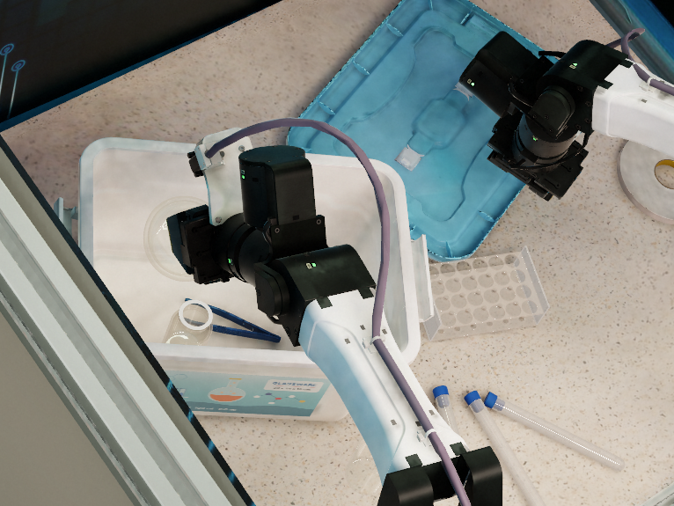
> From the camera, how far is the surface at x=669, y=365?
Roughly 2.20m
> Length of the straight line joining the blue tweezers at x=268, y=335 and the clear test tube at x=521, y=478?
Roughly 0.30m
> What's the depth to the blue tweezers at x=268, y=335?
Roughly 2.07m
> The clear test tube at x=521, y=478 and the surface at x=74, y=453: which of them is farther from the lens?
The clear test tube at x=521, y=478
> The surface at x=421, y=452 vs the surface at x=523, y=236, which is nearer the lens?
The surface at x=421, y=452
> Find the depth of the test tube rack at x=528, y=309.
Roughly 2.19m
> Is the surface at x=658, y=391 nearer than 3.4m to the camera or not?
Yes
